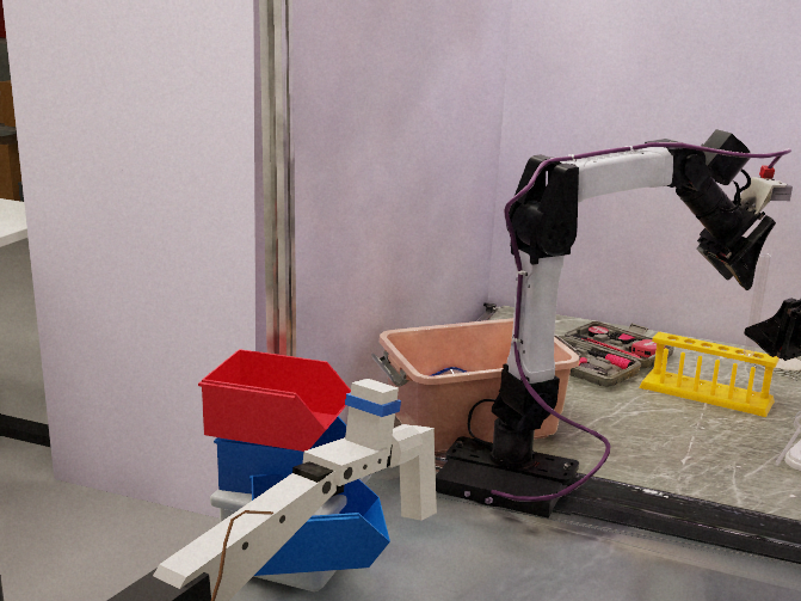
Looking at this picture, how long is the yellow test tube rack located at x=667, y=381?
Answer:
0.22 meters
Does a 0.05 meters opening suffice to grasp the yellow test tube rack located at x=667, y=381 across its width?
Answer:
Nope
